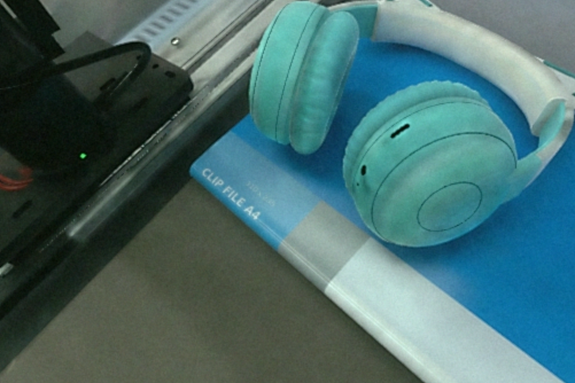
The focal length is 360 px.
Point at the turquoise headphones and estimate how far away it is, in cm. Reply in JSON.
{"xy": [455, 157], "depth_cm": 15.3}
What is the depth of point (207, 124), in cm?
30.7
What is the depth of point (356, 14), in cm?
26.4
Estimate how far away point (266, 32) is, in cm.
19.2
